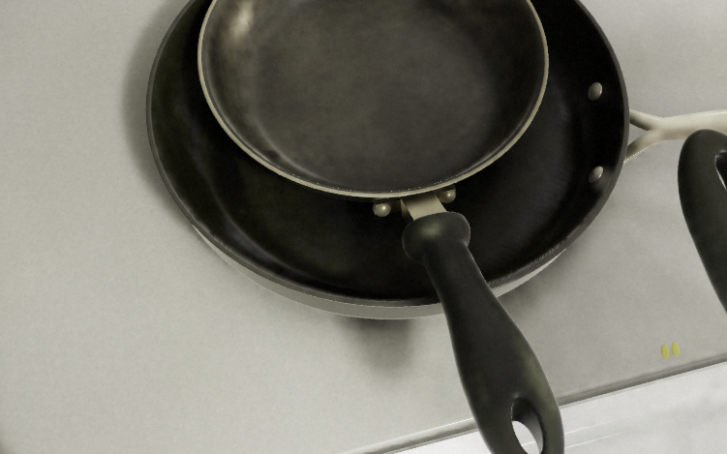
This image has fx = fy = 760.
(1) Could you estimate how far the black frying pan at (445, 61) is from the camera?
Solution: 469 millimeters
(2) Kindly provide the distance between the black frying pan at (445, 61) and the surface at (470, 14).
Solution: 37 millimeters
(3) what depth is the surface at (171, 215) at
Solution: 429 millimeters
(4) For this image, determine the depth of the surface at (470, 14).
Solution: 477 millimeters
(5) Give me the depth of the surface at (222, 447).
Solution: 367 millimeters
(6) Estimate the real-world distance between the surface at (394, 179) and the surface at (171, 215).
Solution: 128 millimeters
(7) distance from camera to the surface at (33, 99)?
Solution: 468 millimeters
(8) Give me the depth of the surface at (394, 179).
Solution: 429 millimeters
